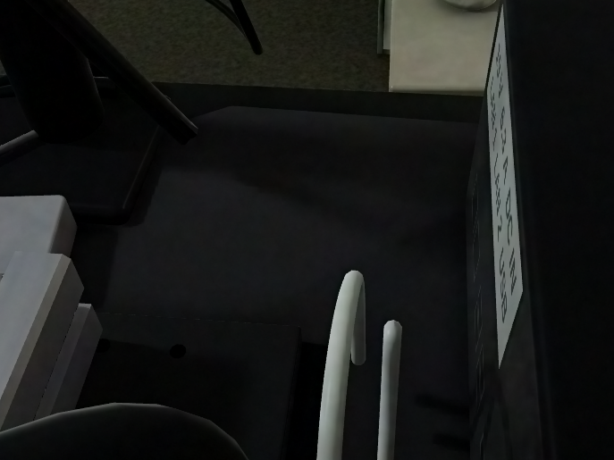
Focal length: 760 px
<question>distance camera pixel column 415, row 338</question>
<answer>25.6 centimetres</answer>
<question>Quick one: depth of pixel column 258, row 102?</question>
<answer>34.6 centimetres</answer>
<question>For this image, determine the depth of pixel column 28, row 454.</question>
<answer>13.5 centimetres</answer>
